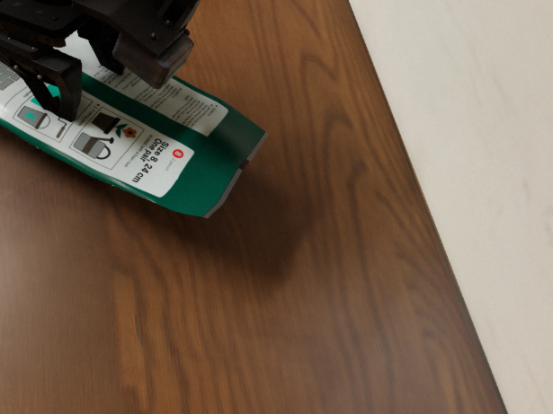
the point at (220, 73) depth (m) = 0.621
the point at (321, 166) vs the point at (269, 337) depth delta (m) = 0.122
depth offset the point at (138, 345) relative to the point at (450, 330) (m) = -0.099
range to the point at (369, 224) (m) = 0.572
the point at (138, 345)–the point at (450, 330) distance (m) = 0.308
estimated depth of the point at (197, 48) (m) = 0.629
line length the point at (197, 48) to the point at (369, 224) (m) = 0.288
